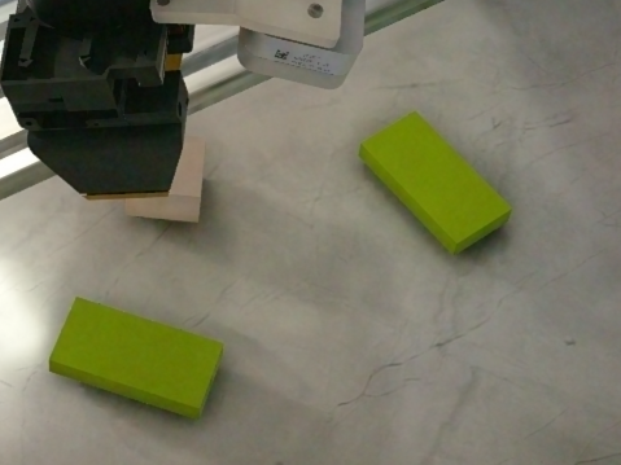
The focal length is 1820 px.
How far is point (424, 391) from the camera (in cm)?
73.6
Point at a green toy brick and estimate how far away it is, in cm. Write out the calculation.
Location: (436, 169)
Edge pixels: (381, 130), (485, 234)
Apparent span = sqrt((485 - 381)^2 + (234 - 130)^2) = 147 px
Actual span: about 6.5 cm
Depth = focal length * actual span / apparent span = 1820 * 6.5 / 147 = 80.5 cm
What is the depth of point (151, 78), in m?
0.654
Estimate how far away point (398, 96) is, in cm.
82.8
